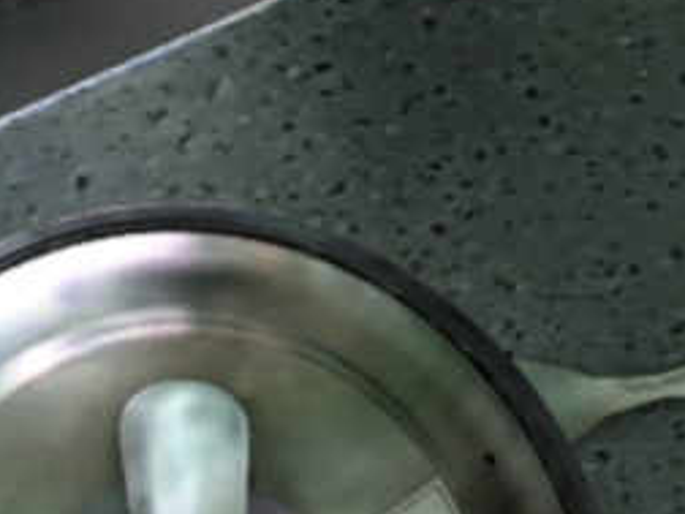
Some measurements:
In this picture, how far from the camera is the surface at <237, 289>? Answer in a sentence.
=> Looking through the camera, the surface at <237, 289> is about 8.4 inches away.
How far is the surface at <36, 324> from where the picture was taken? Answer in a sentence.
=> Relative to the camera, the surface at <36, 324> sits at a depth of 7.3 inches.
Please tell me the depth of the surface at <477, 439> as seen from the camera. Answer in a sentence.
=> The surface at <477, 439> sits 8.7 inches from the camera.
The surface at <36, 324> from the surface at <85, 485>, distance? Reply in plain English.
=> Straight-line distance, the surface at <36, 324> to the surface at <85, 485>: 2.3 inches.
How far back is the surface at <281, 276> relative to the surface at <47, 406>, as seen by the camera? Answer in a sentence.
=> With the surface at <47, 406> set to zero depth, the surface at <281, 276> sits at 2.1 inches.
